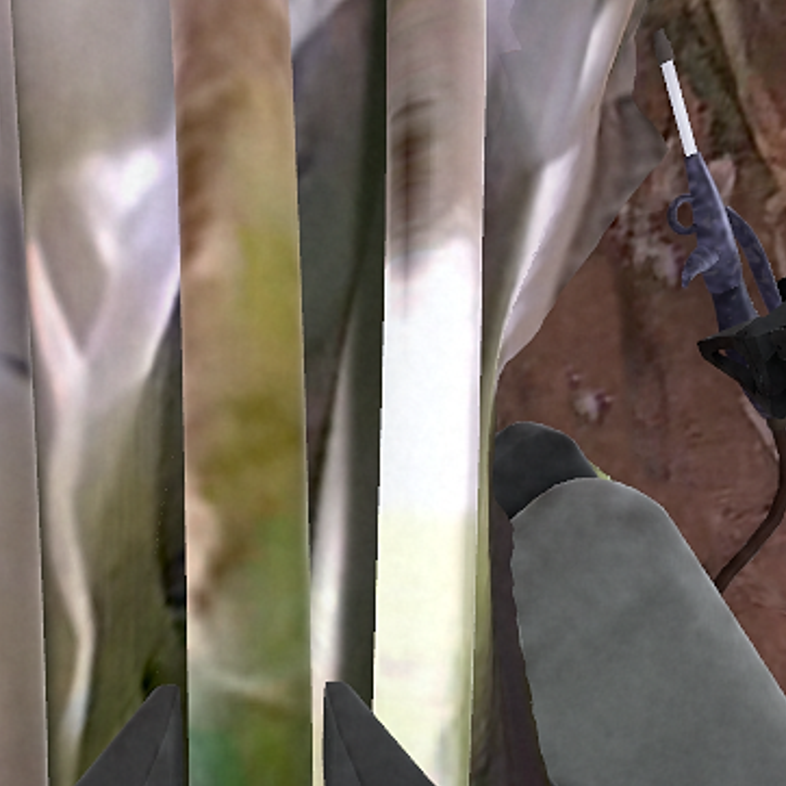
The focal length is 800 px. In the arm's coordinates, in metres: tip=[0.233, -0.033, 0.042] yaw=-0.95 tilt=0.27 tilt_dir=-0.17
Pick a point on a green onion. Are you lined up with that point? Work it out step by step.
Green onion: at (426, 55)
Spot straight below the gripper: (238, 677)
Offset right in the picture ≈ 0.047 m
Offset up in the picture ≈ 0.103 m
Picture right, in the arm's axes = (cos(yaw), sin(yaw)) = (cos(-0.95), sin(-0.95)) = (0.582, -0.813)
Picture up, in the arm's axes = (-sin(yaw), cos(yaw)) = (0.813, 0.582)
Move = offset right × picture right + offset up × picture up = 0.047 × (0.582, -0.813) + 0.103 × (0.813, 0.582) = (0.111, 0.022) m
New position = tip + move = (0.233, -0.033) + (0.111, 0.022) = (0.344, -0.011) m
Length of the move = √(0.111² + 0.022²) = 0.113 m
Lined up (within 0.02 m)? 0.113 ≥ 0.02, so no
